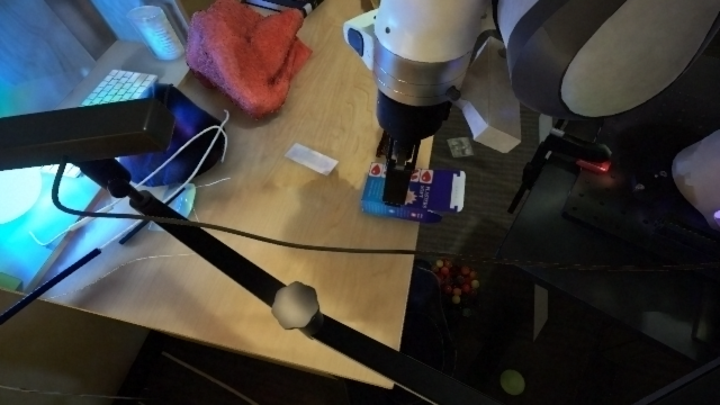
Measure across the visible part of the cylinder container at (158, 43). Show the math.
Real span ~ 7.1 cm
Edge pixels: (147, 46), (174, 30)
Span in pixels = sqrt((174 - 147)**2 + (46 - 30)**2) = 31 px
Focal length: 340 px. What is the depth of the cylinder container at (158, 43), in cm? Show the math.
Depth = focal length * real span / span in pixels = 340 * 7.1 / 31 = 77.9 cm
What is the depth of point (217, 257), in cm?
30.8
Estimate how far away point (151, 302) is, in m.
0.482
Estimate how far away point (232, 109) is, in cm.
68.4
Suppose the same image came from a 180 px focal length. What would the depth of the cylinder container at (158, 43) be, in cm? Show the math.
Depth = focal length * real span / span in pixels = 180 * 7.1 / 31 = 41.2 cm
